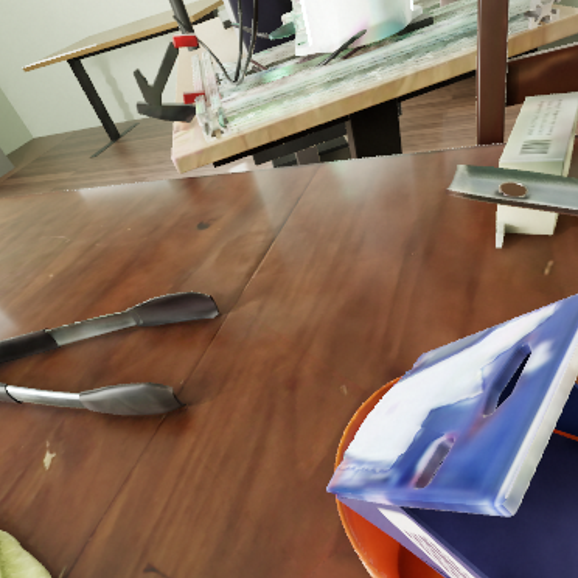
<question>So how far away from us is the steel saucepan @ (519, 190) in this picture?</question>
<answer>19.3 cm</answer>
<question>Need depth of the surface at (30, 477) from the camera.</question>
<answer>26.8 cm</answer>
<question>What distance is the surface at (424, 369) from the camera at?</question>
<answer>13.1 cm</answer>
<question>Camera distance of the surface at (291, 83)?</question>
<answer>60.0 cm</answer>
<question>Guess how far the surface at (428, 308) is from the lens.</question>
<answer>28.5 cm</answer>
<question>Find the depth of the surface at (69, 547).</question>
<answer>22.3 cm</answer>
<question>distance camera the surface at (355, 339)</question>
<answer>28.2 cm</answer>
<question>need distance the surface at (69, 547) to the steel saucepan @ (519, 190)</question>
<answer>28.6 cm</answer>
